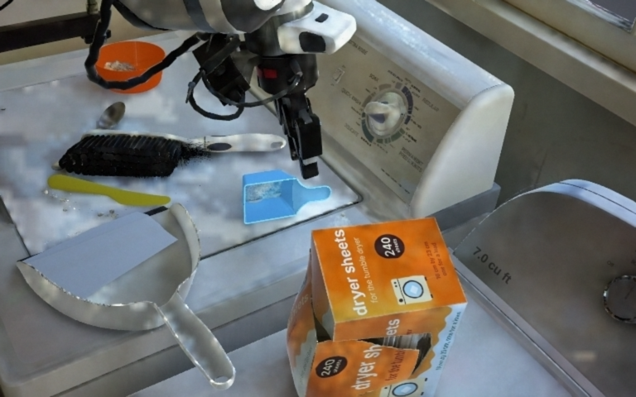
**Estimate how far from the lens the yellow plastic knife seen at [78, 184] is.**
Looks like 981mm.

**Checking: how far is the washer cycle dial seen at [383, 110] from my camera right now?**
That's 991mm.

**Estimate the distance from the camera to the pale blue-grey sheet seen at [118, 251].**
I'd estimate 888mm.

